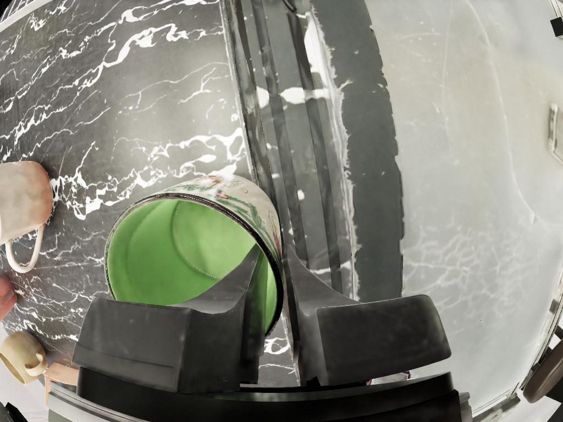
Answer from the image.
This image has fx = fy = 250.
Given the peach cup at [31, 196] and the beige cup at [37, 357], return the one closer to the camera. The peach cup.
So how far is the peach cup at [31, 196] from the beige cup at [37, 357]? About 35.3cm.
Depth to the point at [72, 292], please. About 24.9cm.
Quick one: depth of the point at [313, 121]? About 20.7cm.
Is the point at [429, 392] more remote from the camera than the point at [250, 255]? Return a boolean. False
